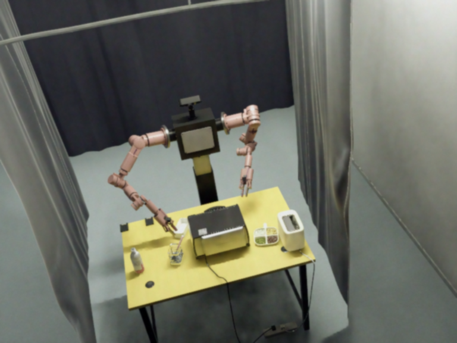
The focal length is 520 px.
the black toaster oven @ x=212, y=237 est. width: 0.36 m
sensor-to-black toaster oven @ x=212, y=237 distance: 3.27 m
